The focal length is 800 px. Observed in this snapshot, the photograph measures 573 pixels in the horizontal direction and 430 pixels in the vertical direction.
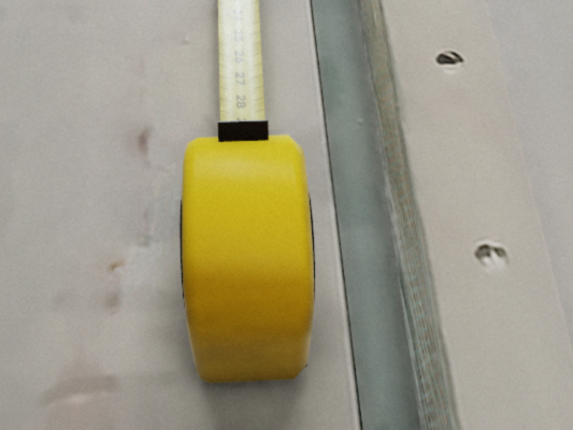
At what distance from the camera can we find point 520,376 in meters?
0.216

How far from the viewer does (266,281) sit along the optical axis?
19.3 centimetres

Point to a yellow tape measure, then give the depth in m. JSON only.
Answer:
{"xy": [269, 202], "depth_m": 0.198}

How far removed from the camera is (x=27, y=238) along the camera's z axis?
255 millimetres

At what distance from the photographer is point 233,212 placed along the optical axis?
196mm

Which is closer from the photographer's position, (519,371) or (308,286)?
(308,286)

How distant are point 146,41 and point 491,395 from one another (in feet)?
0.575

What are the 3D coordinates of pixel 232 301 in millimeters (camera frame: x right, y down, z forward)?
(-13, 21, 194)

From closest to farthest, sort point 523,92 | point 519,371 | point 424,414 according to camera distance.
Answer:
point 519,371 → point 424,414 → point 523,92

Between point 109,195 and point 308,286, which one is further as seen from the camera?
point 109,195

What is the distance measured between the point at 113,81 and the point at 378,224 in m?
0.107

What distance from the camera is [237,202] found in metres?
0.198

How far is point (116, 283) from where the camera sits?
24.7cm

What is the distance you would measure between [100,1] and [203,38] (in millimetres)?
44

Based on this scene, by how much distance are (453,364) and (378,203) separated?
0.269 feet

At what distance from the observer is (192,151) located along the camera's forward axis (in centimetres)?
20.8

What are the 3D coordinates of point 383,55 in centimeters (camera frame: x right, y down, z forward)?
(3.4, -5.6, 28.0)

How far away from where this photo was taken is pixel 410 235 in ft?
0.812
